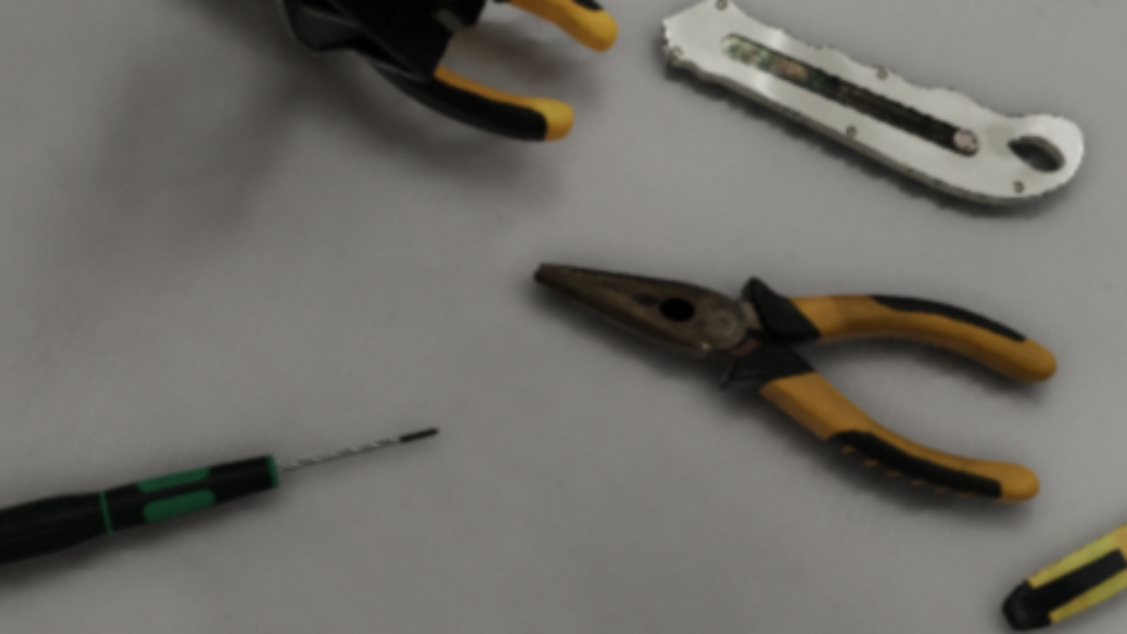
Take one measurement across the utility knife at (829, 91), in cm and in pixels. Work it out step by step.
True size ≈ 14.0 cm
Edge pixels: (661, 32), (1070, 177)
Size in the image = √((1070 - 661)² + (177 - 32)²) = 434 px
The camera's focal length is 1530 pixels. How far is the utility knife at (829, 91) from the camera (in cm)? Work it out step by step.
Depth = focal length × true size / size in the image = 1530 × 14.0 / 434 = 49.4 cm
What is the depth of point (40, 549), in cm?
43.0
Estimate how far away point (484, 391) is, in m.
0.467
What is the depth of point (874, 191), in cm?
49.9
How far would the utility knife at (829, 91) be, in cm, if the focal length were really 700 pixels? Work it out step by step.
Depth = focal length × true size / size in the image = 700 × 14.0 / 434 = 22.6 cm
